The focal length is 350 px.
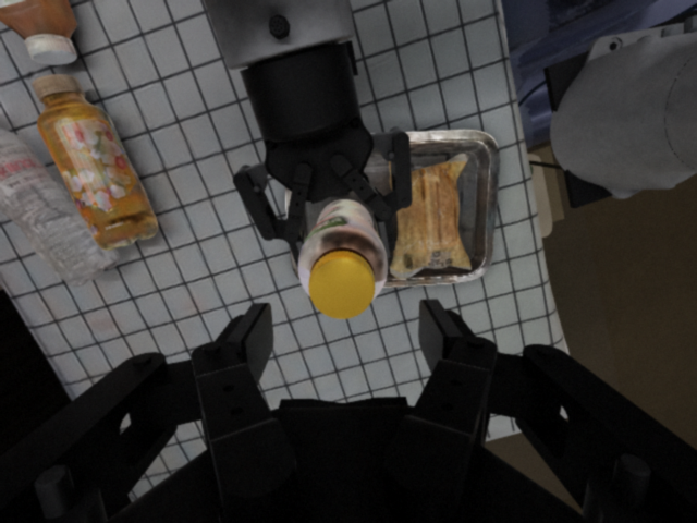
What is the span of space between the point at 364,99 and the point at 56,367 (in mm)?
565

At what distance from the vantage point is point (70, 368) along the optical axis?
0.507 meters

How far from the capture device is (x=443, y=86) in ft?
1.345

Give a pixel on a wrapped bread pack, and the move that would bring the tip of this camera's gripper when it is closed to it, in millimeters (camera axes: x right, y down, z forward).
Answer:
(437, 204), offset (105, -93, 257)

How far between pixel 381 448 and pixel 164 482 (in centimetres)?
4.1

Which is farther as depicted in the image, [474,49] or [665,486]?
[474,49]

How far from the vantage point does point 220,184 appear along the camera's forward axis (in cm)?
43.8

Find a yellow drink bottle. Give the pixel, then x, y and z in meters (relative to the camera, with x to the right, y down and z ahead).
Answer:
(71, 119), at (-0.281, -0.144, 0.357)

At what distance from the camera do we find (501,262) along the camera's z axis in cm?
46.7

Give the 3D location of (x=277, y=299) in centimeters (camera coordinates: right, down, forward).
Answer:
(-9.7, 5.1, 47.9)

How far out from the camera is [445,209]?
1.356 ft

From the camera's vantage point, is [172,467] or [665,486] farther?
[172,467]

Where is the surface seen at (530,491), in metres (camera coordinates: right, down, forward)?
(0.031, 0.039, 0.060)

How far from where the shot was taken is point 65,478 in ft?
0.213

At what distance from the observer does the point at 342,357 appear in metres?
0.504

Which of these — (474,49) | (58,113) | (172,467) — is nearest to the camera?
(58,113)

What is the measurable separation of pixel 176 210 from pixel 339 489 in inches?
17.88

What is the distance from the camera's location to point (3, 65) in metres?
0.402

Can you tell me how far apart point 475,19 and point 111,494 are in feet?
1.606
